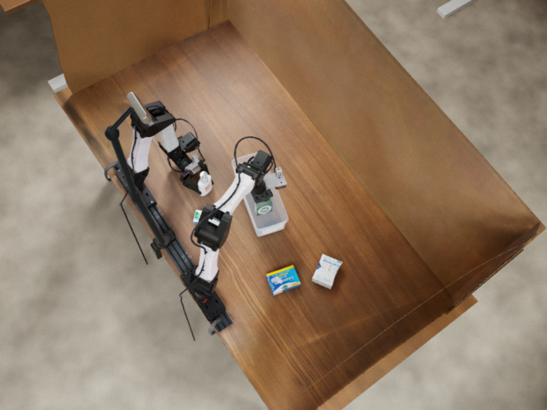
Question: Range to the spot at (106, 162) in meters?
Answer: 2.44 m

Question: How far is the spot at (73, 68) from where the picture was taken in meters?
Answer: 2.45 m

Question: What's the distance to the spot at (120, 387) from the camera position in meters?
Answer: 2.79 m

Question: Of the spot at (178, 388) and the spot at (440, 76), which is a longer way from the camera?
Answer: the spot at (440, 76)

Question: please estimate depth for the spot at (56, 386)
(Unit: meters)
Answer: 2.79 m

